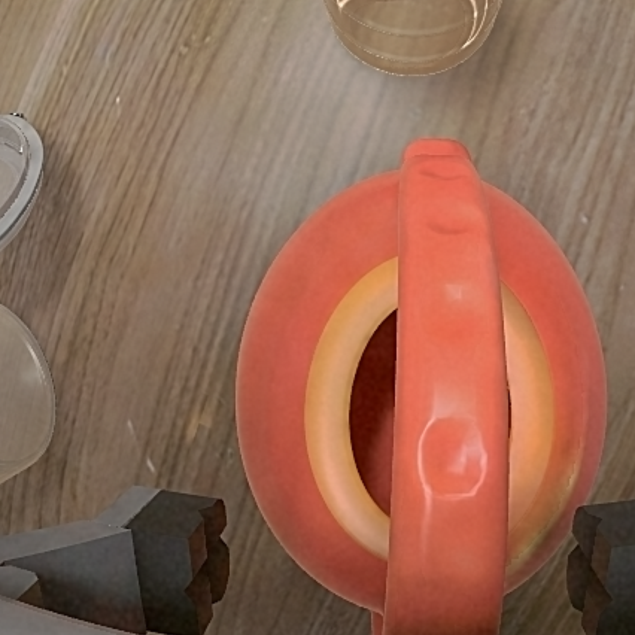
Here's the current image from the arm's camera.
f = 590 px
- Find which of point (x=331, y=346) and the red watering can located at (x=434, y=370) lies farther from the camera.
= point (x=331, y=346)
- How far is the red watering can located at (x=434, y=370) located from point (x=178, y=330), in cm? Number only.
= 16.6
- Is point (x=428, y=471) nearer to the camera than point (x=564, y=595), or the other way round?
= point (x=428, y=471)
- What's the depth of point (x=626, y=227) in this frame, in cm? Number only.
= 19.4
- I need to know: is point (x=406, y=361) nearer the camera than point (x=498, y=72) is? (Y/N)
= Y
